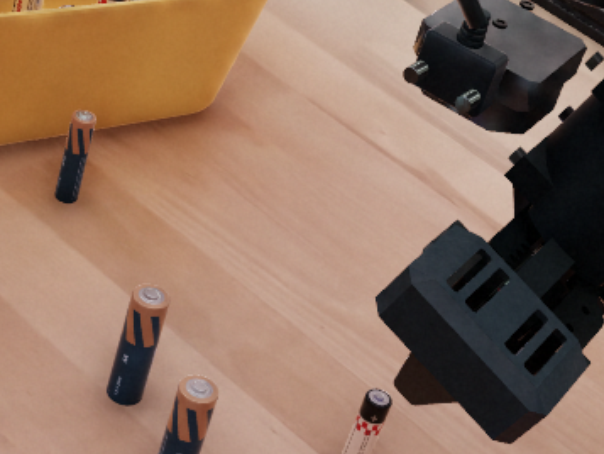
Is pixel <403, 99> located more distant from the camera compared to the small copper top battery at <76, 161>? True or false?
=> True.
What's the z-distance of pixel <119, 419> from the camera, in inches? Roughly is fine.
=> 23 inches.
Depth reading at pixel <190, 60>, in inches? Roughly is fine.
=> 28 inches.
How far does the camera sit from pixel <97, 31>, in inches? Roughly is fine.
=> 26 inches.
Estimate depth: pixel <54, 209>. Use inches. Roughly is fine.
=> 27 inches.
Depth estimate for pixel <369, 310>, please. Use inches. Roughly is fine.
=> 27 inches.
